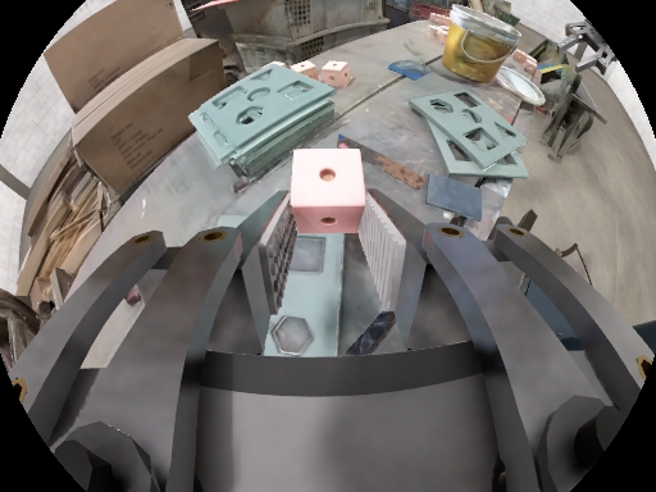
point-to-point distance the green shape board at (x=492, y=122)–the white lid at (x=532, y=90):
0.27 metres
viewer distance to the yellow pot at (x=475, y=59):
0.24 metres
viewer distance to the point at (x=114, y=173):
0.54 metres
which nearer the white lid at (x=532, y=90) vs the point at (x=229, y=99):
the point at (x=229, y=99)
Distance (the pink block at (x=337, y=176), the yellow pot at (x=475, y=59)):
0.39 metres
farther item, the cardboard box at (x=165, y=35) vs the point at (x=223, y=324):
the cardboard box at (x=165, y=35)
